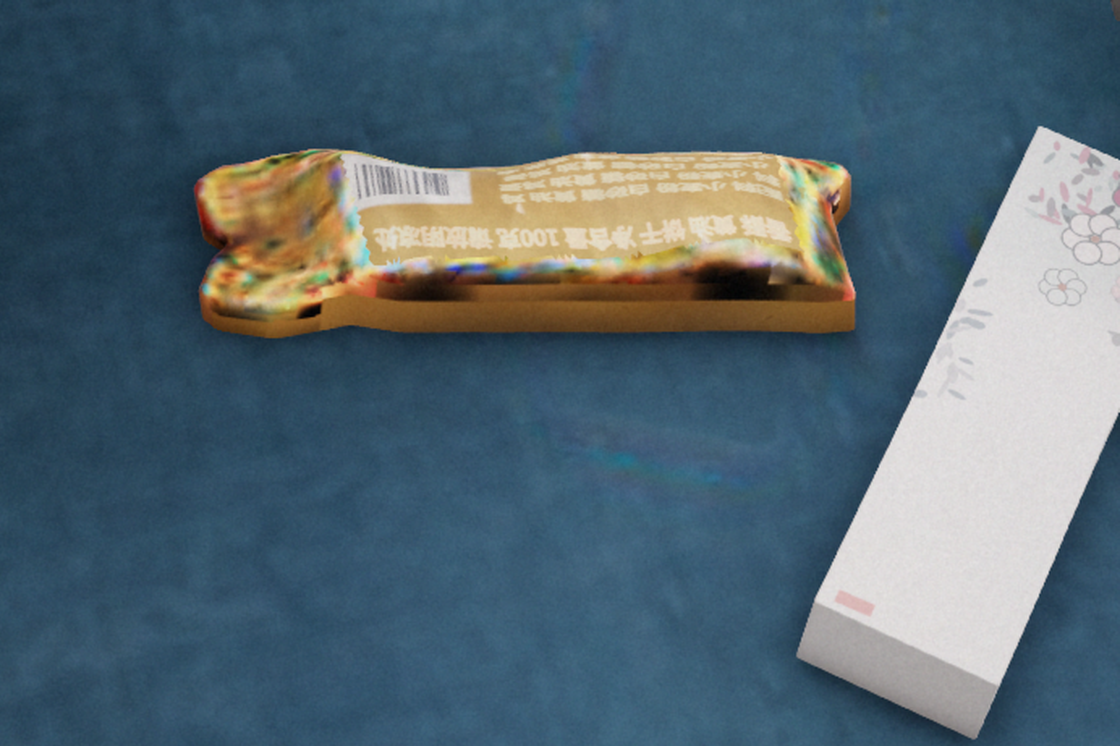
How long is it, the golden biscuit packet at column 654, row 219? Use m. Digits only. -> 0.20
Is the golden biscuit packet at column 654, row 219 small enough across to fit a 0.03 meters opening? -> no
